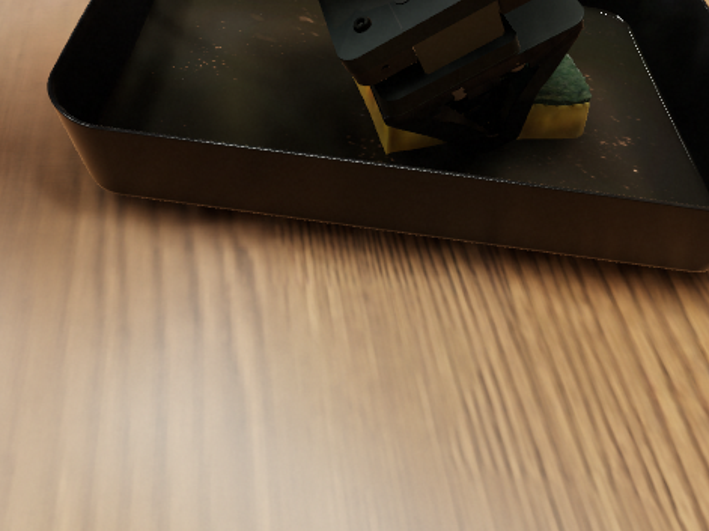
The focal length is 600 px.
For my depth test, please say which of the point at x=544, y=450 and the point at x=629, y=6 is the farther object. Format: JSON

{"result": "point at x=629, y=6"}

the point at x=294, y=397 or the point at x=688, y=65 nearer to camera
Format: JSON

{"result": "point at x=294, y=397"}

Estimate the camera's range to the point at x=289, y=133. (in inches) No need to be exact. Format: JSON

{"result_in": 10}

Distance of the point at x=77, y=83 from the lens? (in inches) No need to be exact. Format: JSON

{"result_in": 8}

